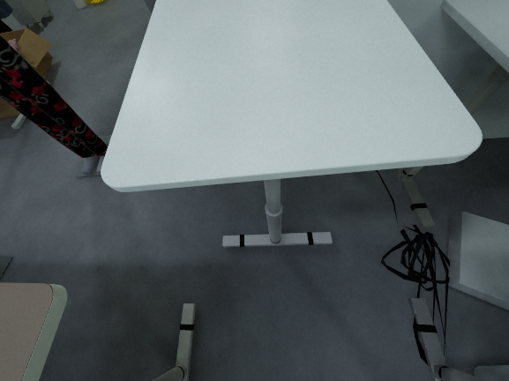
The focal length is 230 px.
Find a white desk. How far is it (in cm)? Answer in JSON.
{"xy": [283, 35], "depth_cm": 51.3}
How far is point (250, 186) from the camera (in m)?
1.322
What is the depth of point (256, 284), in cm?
105.3
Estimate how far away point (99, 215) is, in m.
1.382
